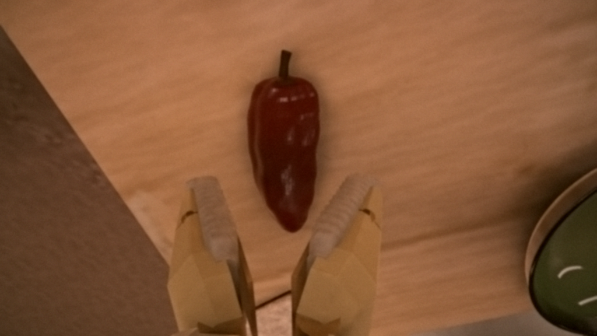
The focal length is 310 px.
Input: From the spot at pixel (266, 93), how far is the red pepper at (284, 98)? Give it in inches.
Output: About 0.5 in
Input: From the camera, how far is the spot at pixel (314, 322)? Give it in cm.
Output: About 8.6 cm
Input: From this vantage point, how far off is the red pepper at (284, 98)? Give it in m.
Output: About 0.192 m
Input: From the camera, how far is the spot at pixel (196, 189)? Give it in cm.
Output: About 14.7 cm
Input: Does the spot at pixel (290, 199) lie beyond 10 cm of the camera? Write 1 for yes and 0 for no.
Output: 1
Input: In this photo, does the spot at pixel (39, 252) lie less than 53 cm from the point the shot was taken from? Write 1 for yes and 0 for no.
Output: 0
